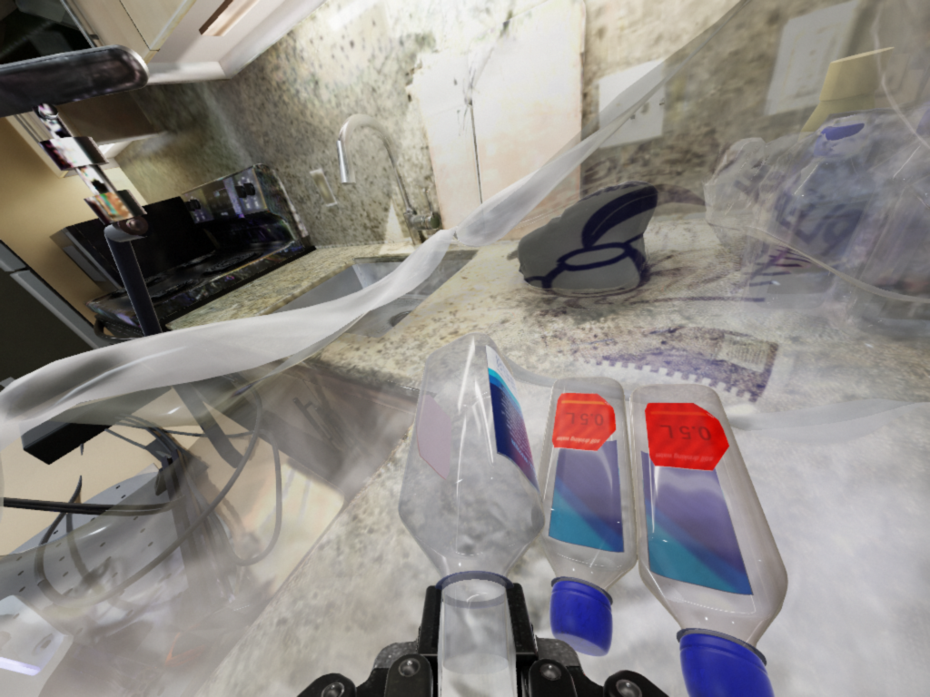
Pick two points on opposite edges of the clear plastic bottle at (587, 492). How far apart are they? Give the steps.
Actual size ≈ 14.9 cm
Endpoints: (587, 376), (587, 585)
Size in the image = 585 - 376 = 209 px
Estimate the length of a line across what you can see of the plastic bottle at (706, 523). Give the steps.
Actual size ≈ 6.8 cm
Endpoints: (636, 551), (760, 503)
Size in the image = √((760 - 636)² + (551 - 503)²) = 133 px
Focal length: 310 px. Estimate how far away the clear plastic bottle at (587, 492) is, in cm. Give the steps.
Depth = focal length × actual size / size in the image = 310 × 14.9 / 209 = 22.1 cm
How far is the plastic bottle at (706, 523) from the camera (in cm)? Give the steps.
Depth = focal length × actual size / size in the image = 310 × 6.8 / 133 = 15.8 cm
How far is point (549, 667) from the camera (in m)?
0.084
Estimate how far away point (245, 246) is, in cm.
148.1
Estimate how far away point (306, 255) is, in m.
1.319
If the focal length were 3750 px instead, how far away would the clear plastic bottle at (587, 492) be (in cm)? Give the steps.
Depth = focal length × actual size / size in the image = 3750 × 14.9 / 209 = 267.3 cm
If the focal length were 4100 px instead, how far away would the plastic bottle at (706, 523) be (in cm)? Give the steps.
Depth = focal length × actual size / size in the image = 4100 × 6.8 / 133 = 209.6 cm
